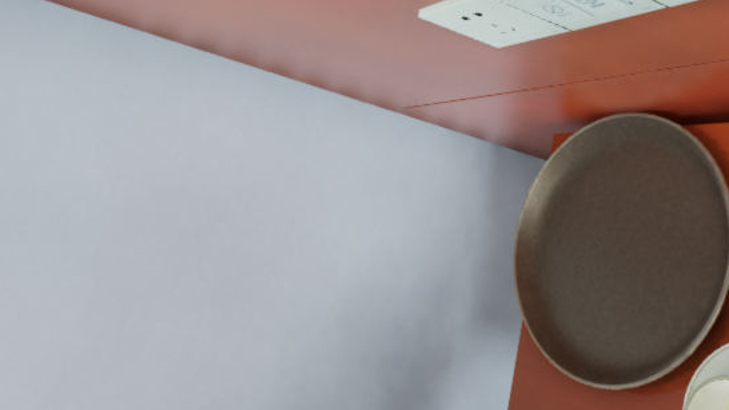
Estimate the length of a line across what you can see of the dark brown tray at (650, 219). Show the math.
Physical span ≈ 27.3 cm
Edges: (624, 113), (624, 388)
Span in pixels = 388 − 113 = 275 px
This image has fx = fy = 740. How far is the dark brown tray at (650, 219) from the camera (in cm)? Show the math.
Distance = focal length × physical span ÷ span in pixels = 740 × 27.3 ÷ 275 = 73.5 cm
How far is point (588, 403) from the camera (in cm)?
74.5
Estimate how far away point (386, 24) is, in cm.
67.4
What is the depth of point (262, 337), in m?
0.943
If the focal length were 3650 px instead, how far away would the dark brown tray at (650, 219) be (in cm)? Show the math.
Distance = focal length × physical span ÷ span in pixels = 3650 × 27.3 ÷ 275 = 362.3 cm
